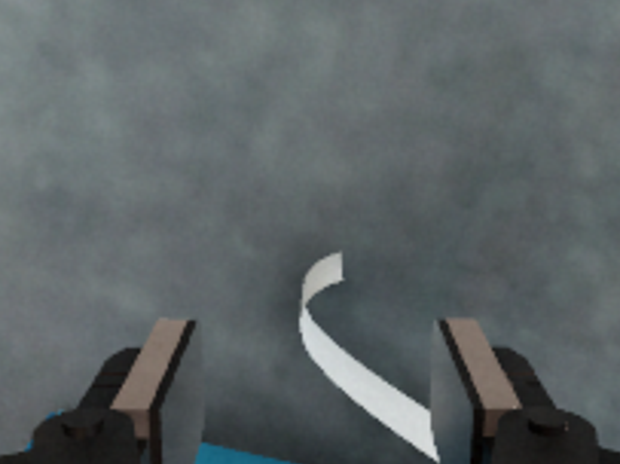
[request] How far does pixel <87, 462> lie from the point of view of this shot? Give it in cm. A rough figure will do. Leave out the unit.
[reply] 10
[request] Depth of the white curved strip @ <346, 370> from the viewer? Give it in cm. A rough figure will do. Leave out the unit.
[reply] 19
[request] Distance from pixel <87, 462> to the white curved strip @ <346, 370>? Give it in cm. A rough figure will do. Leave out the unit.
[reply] 9
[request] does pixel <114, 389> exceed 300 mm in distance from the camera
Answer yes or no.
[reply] no
